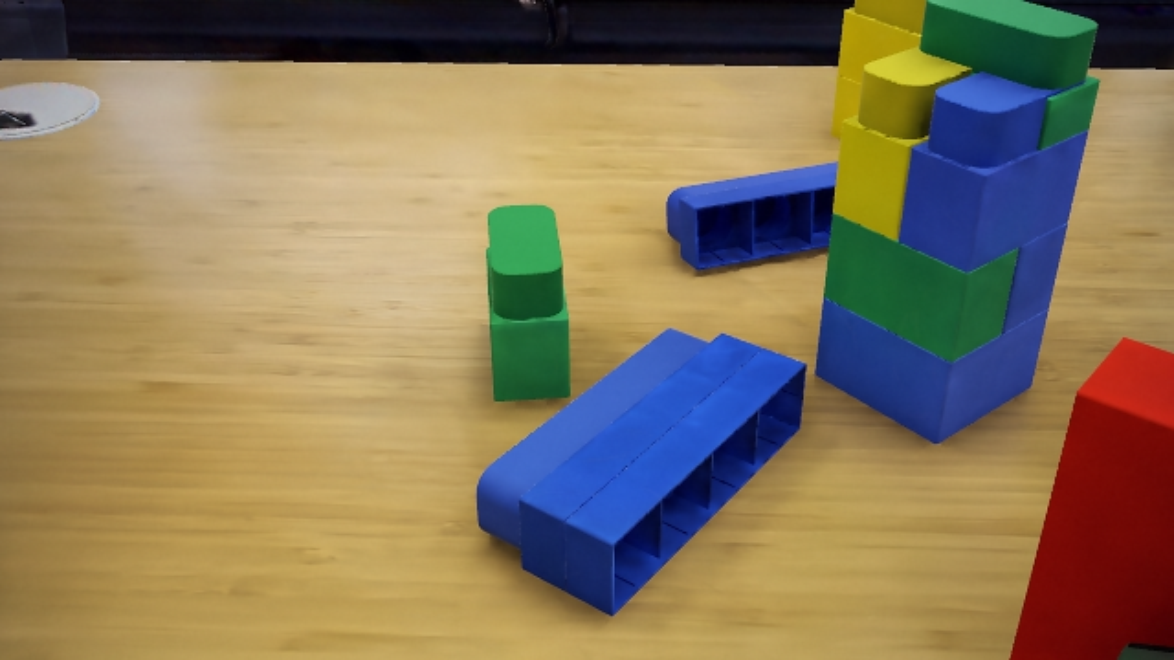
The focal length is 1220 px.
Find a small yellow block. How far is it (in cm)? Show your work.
Pixel: (916, 77)
Edge pixels: (851, 221), (925, 53)
Size in the image = √((925 − 851)² + (221 − 53)²) = 184 px
Actual size ≈ 6.7 cm
Distance from the camera = focal length × actual size ÷ size in the image = 1220 × 6.7 ÷ 184 = 44.4 cm
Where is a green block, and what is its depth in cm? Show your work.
Pixel: (870, 264)
Edge pixels: (825, 275), (1006, 309)
Size in the image = √((1006 − 825)² + (309 − 275)²) = 184 px
Actual size ≈ 6.9 cm
Distance from the camera = focal length × actual size ÷ size in the image = 1220 × 6.9 ÷ 184 = 45.8 cm
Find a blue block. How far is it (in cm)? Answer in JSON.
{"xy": [747, 233], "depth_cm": 59.2}
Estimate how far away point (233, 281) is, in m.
0.58
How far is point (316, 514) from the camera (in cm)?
43.8
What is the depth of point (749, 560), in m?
0.42
